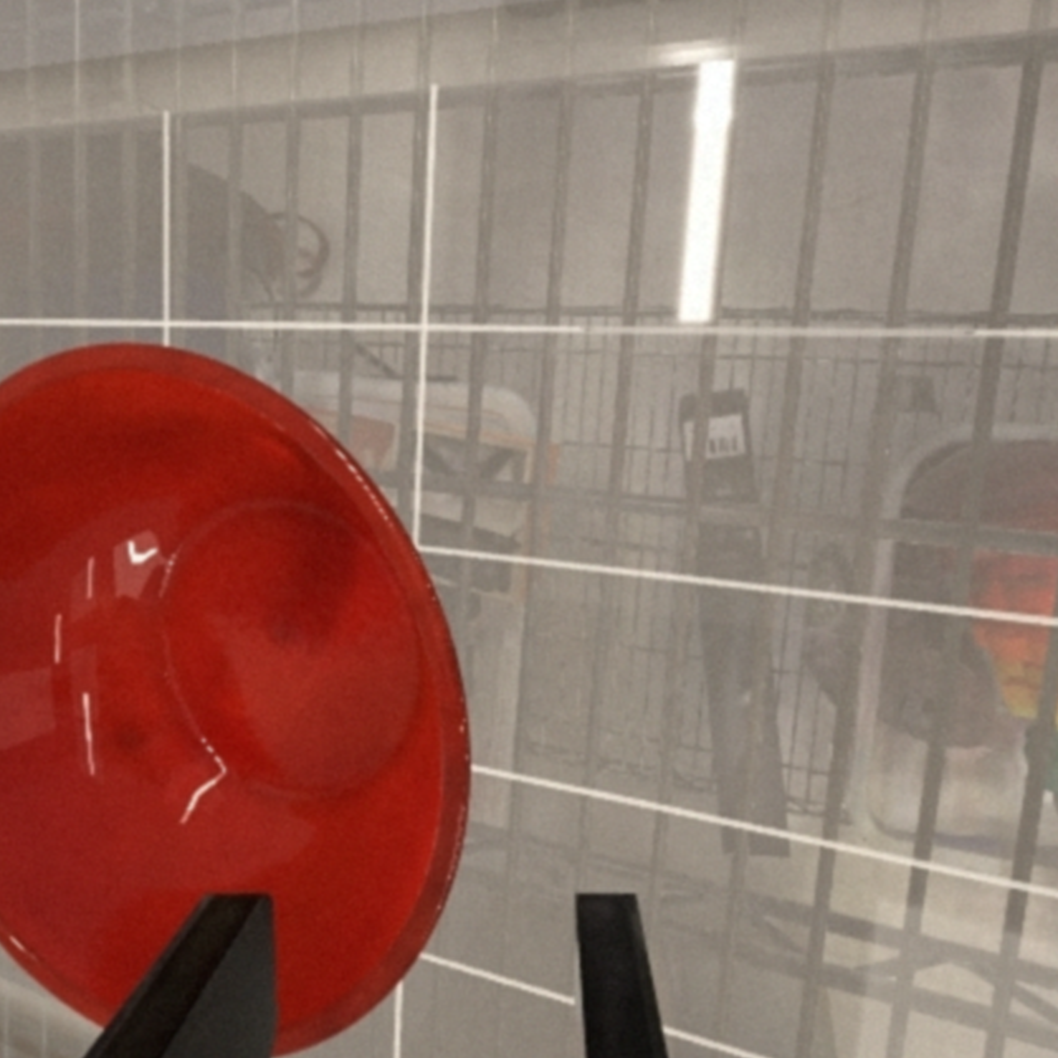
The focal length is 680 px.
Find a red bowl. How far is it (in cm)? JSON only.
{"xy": [191, 565], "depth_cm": 20.7}
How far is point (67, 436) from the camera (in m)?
0.169
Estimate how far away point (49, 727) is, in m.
0.195
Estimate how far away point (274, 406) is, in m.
0.131
